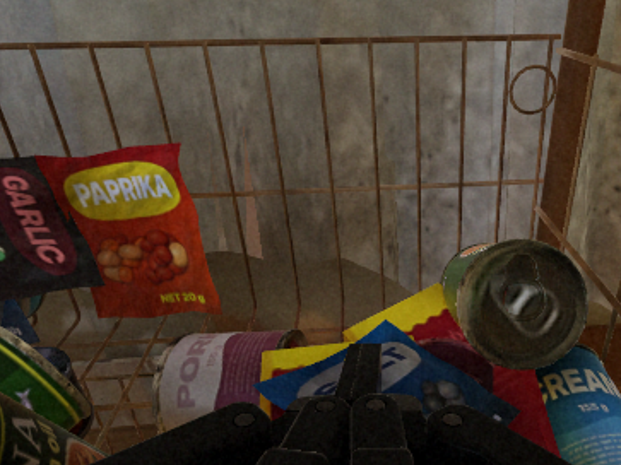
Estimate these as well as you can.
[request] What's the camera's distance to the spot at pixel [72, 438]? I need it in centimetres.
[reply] About 15.1 cm.
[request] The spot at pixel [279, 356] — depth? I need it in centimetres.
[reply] About 20.6 cm.
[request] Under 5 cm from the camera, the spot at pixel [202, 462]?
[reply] No.
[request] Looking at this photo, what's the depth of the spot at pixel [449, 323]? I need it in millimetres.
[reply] About 234 mm.
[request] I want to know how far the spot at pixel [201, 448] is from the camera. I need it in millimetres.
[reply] About 102 mm.
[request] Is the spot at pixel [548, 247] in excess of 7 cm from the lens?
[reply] Yes.
